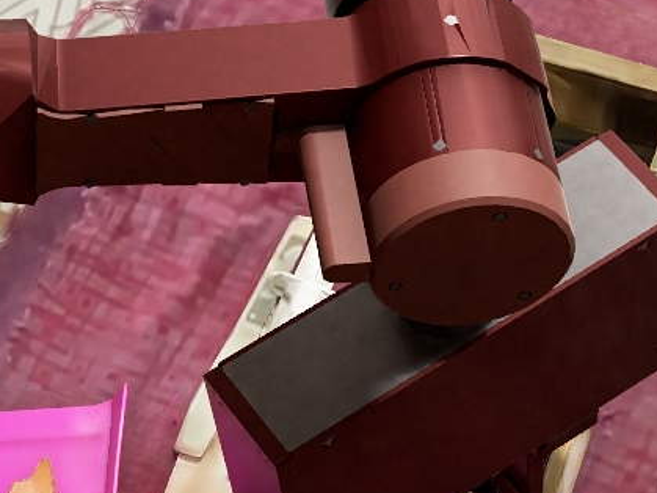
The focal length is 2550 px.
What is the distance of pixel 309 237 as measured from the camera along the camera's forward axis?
110.6 cm

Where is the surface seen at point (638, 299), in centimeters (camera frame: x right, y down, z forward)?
(10.3, 1.7, 84.5)

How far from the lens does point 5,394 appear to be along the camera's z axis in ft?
3.51

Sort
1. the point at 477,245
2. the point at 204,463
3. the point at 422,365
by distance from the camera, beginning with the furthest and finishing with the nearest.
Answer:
1. the point at 204,463
2. the point at 422,365
3. the point at 477,245

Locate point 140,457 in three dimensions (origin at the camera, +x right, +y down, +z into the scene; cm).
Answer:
(-7.7, 8.7, 105.1)

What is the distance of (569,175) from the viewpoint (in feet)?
2.75

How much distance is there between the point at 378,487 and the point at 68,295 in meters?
0.30

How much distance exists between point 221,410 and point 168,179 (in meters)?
0.15

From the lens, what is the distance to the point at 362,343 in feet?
2.65

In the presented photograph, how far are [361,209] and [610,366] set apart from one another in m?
0.23

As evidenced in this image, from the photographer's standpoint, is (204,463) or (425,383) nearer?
(425,383)

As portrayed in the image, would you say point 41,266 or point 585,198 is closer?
point 585,198

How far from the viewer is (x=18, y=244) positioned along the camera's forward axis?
1112mm

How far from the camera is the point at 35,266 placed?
110.5 cm

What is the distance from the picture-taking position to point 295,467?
2.590ft

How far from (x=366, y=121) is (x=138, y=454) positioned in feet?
1.37

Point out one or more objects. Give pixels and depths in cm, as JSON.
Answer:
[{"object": "wooden craft stick", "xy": [203, 487], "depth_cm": 103.7}]

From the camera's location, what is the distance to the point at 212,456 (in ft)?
3.43
